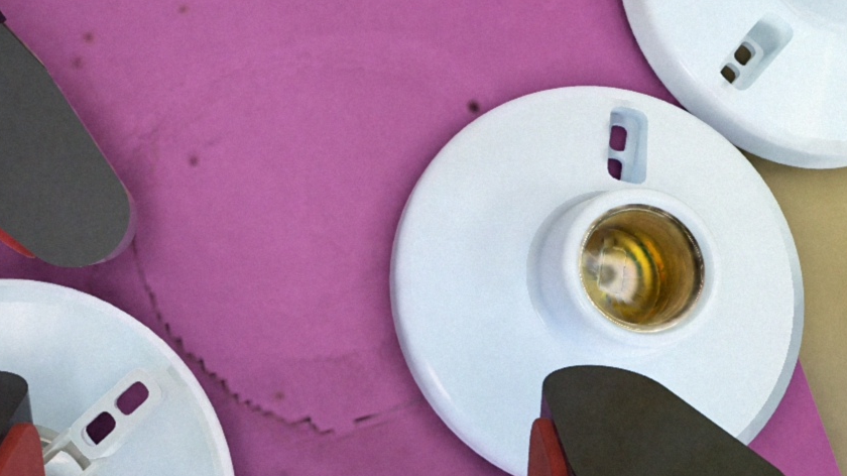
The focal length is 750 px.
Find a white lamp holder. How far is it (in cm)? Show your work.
Position in the image: (511, 275)
Edges: (391, 308), (794, 244)
Size in the image = sqrt((794 - 391)^2 + (308 - 244)^2) = 408 px
Real size ≈ 11.2 cm
Distance = focal length * real size / size in the image = 750 * 11.2 / 408 = 20.6 cm
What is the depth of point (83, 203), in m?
0.171
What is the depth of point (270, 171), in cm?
22.0
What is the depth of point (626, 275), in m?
0.199
